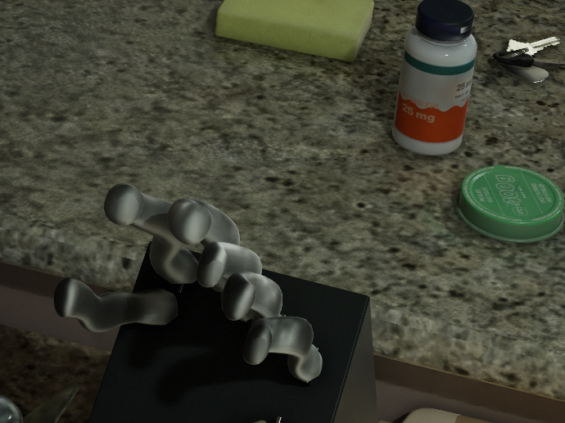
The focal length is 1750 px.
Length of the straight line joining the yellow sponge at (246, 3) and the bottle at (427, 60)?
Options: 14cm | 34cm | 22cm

22cm

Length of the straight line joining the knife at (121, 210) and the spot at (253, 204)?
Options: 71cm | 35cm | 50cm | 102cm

35cm

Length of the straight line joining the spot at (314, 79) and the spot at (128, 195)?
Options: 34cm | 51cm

51cm

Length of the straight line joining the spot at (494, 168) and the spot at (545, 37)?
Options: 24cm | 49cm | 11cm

24cm

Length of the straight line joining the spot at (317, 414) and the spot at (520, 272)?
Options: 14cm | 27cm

27cm

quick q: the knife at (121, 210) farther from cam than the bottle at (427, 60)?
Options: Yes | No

No

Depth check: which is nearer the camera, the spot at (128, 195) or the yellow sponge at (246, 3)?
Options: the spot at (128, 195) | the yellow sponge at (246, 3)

the spot at (128, 195)

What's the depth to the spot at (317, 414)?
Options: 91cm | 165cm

91cm

